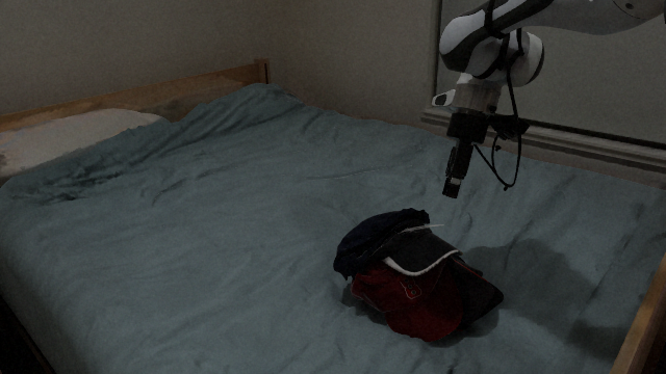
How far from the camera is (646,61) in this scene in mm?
1755

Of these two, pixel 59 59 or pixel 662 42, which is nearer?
pixel 662 42

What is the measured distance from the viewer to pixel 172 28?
7.638ft

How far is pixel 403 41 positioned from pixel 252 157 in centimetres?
107.9

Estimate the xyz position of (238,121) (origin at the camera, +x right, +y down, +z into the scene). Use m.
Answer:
(-0.395, -0.277, 1.943)

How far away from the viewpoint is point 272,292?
3.415 feet

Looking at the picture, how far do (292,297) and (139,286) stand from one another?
35.5 cm

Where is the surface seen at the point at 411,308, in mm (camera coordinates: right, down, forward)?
(150, 232, 886)

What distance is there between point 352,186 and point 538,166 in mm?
645

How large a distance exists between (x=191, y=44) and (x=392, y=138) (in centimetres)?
125.3

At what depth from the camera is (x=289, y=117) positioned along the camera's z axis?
213.7cm

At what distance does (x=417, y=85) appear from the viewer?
2379mm

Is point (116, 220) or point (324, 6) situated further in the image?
point (324, 6)

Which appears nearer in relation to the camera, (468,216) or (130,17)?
(468,216)

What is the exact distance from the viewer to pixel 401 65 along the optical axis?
2.405 meters

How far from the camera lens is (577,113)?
1983 mm

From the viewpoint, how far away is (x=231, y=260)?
1.153 meters

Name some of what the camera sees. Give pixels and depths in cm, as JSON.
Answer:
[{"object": "black cap", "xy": [395, 251], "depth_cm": 91.0}, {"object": "red cap", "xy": [401, 296], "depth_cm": 88.0}]
